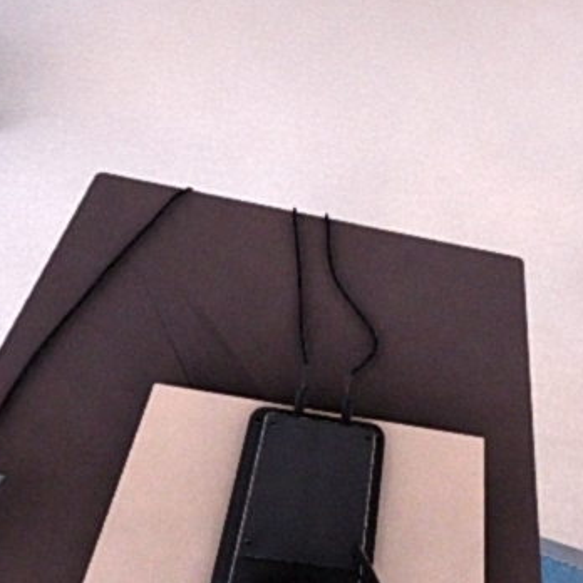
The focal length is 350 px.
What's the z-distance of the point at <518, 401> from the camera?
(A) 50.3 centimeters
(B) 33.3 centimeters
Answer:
B
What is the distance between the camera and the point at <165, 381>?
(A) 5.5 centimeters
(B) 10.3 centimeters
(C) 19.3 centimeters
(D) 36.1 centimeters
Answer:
D
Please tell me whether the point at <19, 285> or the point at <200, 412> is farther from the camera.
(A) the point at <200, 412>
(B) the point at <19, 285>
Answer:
B
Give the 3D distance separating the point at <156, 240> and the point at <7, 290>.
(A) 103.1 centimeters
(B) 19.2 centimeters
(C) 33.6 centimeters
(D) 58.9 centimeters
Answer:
A
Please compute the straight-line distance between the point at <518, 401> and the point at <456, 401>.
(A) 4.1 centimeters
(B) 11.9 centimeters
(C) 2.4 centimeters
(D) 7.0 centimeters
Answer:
D
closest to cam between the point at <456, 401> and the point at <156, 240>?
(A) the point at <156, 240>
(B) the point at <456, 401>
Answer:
B
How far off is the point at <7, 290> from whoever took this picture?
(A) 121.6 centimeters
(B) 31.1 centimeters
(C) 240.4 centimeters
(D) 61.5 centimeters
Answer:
A
